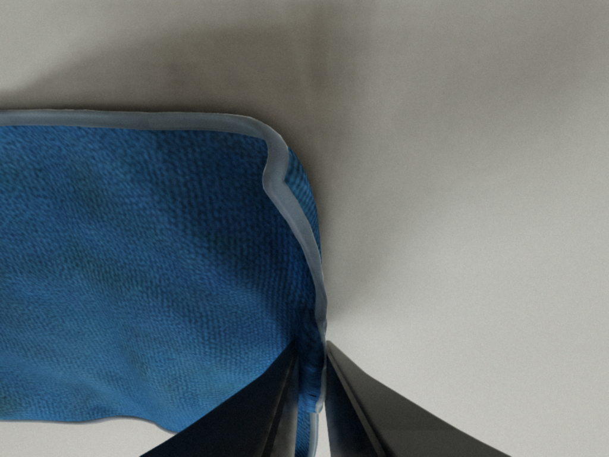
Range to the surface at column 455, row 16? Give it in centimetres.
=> 6.0cm
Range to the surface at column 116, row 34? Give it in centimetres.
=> 6.3cm
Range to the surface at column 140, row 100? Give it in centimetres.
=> 7.0cm
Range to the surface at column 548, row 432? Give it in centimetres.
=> 15.7cm
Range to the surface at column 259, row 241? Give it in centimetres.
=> 7.5cm
